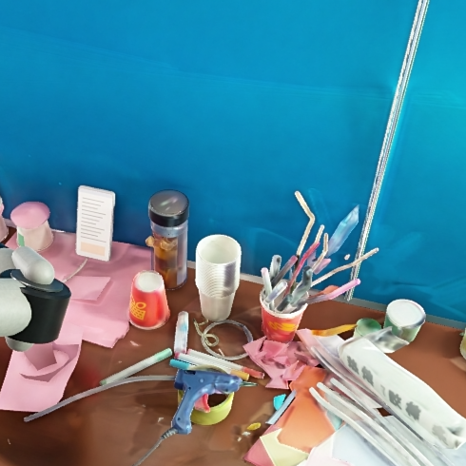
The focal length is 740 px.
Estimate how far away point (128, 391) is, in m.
1.227
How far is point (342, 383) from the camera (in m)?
1.223
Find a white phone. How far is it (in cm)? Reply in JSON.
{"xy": [93, 243], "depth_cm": 141.8}
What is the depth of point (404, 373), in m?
1.173
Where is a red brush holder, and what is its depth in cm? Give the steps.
Location: (271, 312)
Edges: (262, 319), (358, 215)
Size in pixels = sqrt((358 - 262)**2 + (319 - 215)**2) = 142 px
Physical size ~ 23.5 cm
Distance = focal length * physical size / size in pixels = 740 * 23.5 / 142 = 122.5 cm
